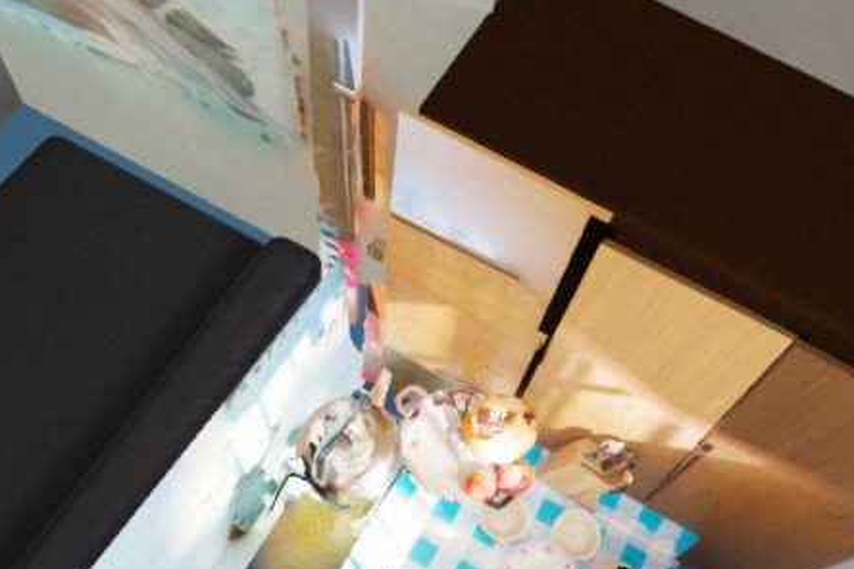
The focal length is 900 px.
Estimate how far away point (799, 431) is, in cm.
151.4
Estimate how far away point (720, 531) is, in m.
2.054
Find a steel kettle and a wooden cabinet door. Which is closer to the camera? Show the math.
Steel kettle: at (349, 485), depth: about 197.9 cm
Wooden cabinet door: at (624, 341), depth: about 156.0 cm
Depths: 156.0 < 197.9
Answer: wooden cabinet door
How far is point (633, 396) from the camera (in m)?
1.719
